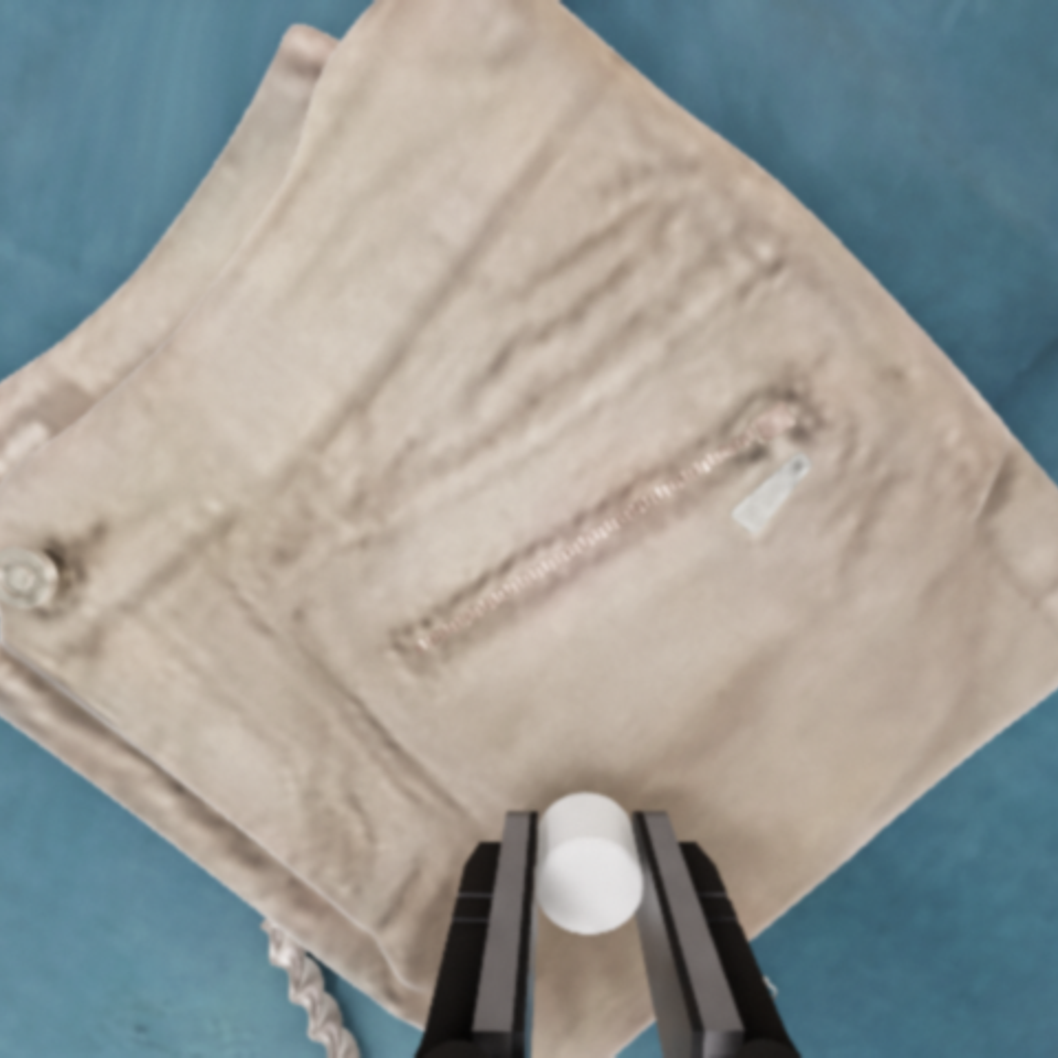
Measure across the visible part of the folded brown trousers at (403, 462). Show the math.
Actual size ~ 23.7 cm
Edge pixels: (156, 245), (850, 855)
Size in pixels = sqrt((850 - 156)**2 + (855 - 245)**2) = 924 px
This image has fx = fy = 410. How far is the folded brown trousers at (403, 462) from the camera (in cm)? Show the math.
Depth = focal length * actual size / size in pixels = 410 * 23.7 / 924 = 10.5 cm
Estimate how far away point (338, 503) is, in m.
0.101
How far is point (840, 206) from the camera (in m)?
0.117
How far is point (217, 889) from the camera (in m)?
0.140
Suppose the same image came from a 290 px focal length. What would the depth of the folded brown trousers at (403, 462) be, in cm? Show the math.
Depth = focal length * actual size / size in pixels = 290 * 23.7 / 924 = 7.4 cm
